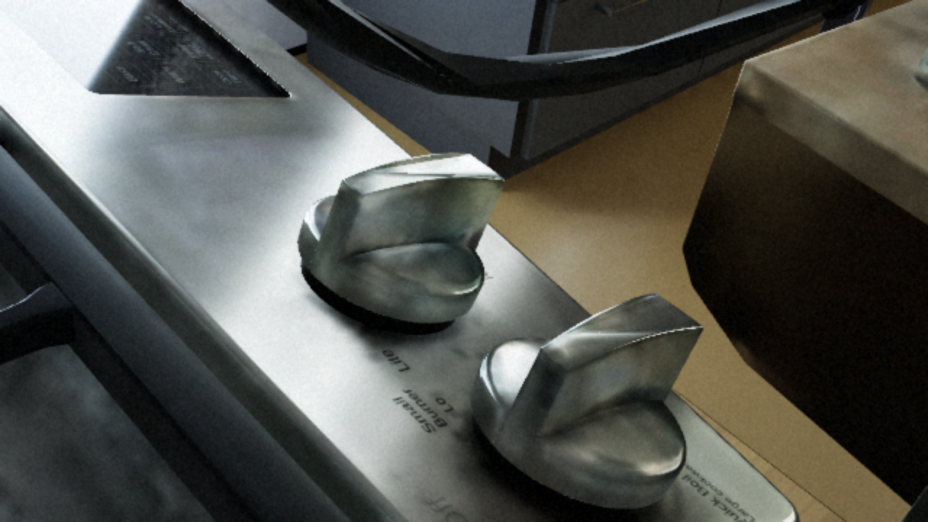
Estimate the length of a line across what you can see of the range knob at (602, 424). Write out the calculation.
Real size ≈ 4.3 cm
Opposite edges: (571, 327), (632, 513)
Apparent size = √((632 − 571)² + (513 − 327)²) = 196 px
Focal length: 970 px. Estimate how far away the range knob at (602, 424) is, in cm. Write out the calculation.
Distance from the camera = focal length × real size / apparent size = 970 × 4.3 / 196 = 21.3 cm
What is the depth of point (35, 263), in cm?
22.1
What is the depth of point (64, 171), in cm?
25.8
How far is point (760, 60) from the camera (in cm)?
43.3
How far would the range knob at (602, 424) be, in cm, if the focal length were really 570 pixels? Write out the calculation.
Distance from the camera = focal length × real size / apparent size = 570 × 4.3 / 196 = 12.5 cm
